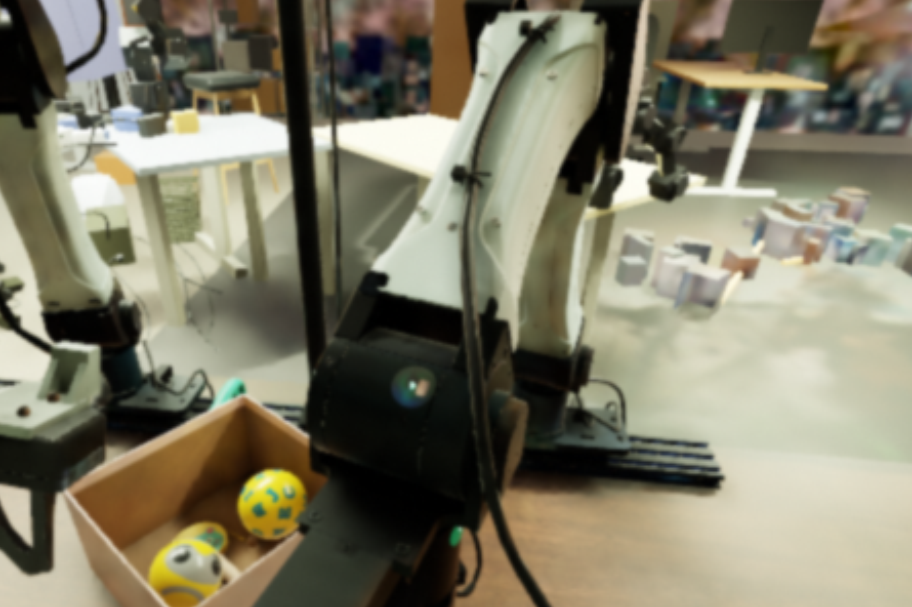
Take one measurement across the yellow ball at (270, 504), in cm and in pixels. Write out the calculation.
Real span ≈ 6.3 cm
Opposite edges: (258, 537), (284, 471)
Span in the image = √((284 − 258)² + (537 − 471)²) = 71 px
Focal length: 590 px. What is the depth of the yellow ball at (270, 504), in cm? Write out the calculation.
Depth = focal length × real span / span in the image = 590 × 6.3 / 71 = 52.4 cm
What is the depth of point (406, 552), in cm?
21.9
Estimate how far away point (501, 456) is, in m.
0.216
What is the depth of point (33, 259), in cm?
55.6
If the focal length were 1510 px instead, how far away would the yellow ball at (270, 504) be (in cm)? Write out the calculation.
Depth = focal length × real span / span in the image = 1510 × 6.3 / 71 = 134.0 cm
